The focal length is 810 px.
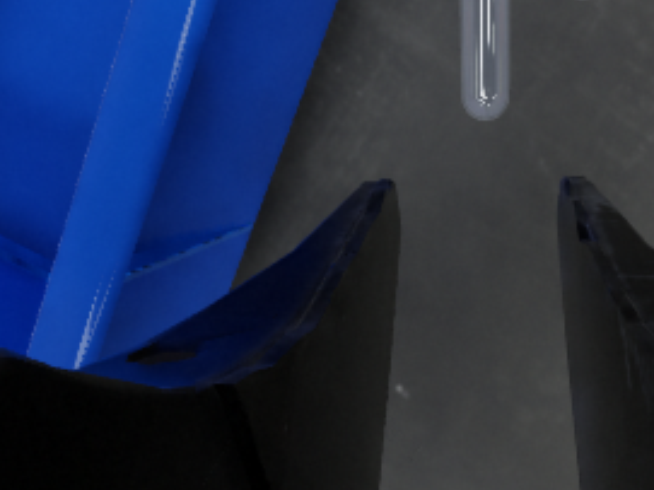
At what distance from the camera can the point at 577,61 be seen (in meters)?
0.191

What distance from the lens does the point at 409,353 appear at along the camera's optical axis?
21.6 centimetres

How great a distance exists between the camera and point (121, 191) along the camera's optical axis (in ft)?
0.444

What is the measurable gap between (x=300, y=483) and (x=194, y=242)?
105 mm

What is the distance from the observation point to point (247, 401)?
6.8 centimetres

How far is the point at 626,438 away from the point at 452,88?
0.134 m

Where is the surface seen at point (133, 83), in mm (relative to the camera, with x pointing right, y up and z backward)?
(-28, 24, -131)

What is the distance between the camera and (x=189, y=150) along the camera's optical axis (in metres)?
0.166

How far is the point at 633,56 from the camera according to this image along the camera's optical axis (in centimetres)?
18.7

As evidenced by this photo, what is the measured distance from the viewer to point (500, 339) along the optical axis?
20.8 centimetres

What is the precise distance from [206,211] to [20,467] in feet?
0.478

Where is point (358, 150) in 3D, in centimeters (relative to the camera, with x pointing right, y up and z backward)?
(0.9, 2.4, -21.1)

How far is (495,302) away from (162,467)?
16.0 cm

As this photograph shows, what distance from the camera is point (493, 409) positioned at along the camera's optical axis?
21.2 centimetres

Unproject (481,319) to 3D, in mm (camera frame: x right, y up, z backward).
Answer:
(41, -20, -209)

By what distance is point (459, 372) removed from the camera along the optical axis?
0.213m
